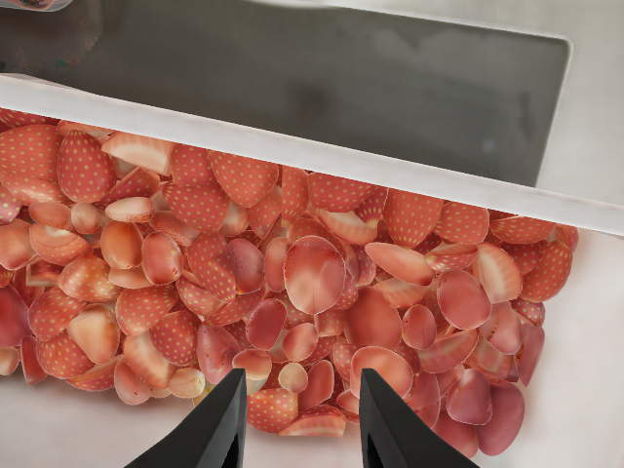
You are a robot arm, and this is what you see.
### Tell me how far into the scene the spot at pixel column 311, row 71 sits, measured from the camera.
9.3 in

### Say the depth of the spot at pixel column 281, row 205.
7.7 in

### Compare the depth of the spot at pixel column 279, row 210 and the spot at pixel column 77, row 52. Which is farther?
the spot at pixel column 77, row 52

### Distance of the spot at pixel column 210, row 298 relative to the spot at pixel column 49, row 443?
3.5 in

